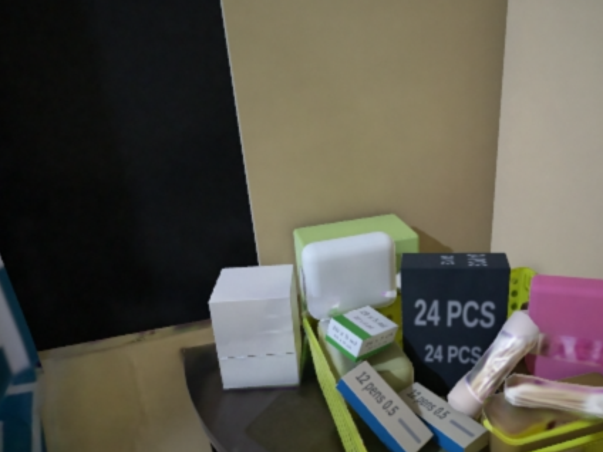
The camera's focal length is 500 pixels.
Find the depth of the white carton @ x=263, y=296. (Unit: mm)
471 millimeters

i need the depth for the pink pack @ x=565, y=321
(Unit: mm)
358 millimeters

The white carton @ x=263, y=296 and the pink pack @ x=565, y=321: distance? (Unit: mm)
261 millimeters

